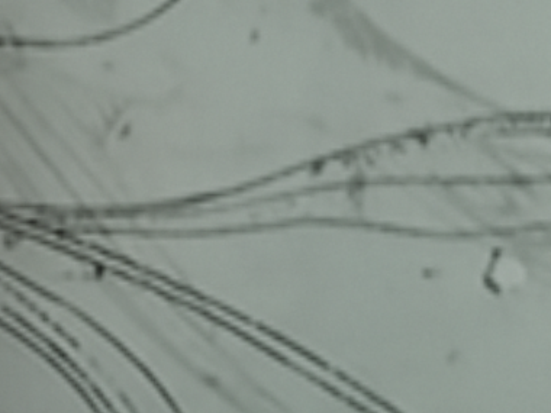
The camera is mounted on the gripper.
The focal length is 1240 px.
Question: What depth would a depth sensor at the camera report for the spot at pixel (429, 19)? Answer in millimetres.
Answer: Approx. 136 millimetres

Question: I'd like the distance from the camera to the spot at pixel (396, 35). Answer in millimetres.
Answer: Approx. 136 millimetres

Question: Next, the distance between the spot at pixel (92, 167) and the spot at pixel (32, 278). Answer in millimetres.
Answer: Approx. 14 millimetres

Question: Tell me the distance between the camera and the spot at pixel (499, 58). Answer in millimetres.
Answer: Approx. 136 millimetres

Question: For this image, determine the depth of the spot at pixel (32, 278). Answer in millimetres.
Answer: Approx. 139 millimetres

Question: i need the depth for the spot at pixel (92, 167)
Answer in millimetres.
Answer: Approx. 139 millimetres

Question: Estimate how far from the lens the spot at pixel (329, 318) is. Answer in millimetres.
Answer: Approx. 138 millimetres

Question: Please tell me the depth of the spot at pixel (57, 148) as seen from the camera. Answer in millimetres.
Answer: Approx. 139 millimetres

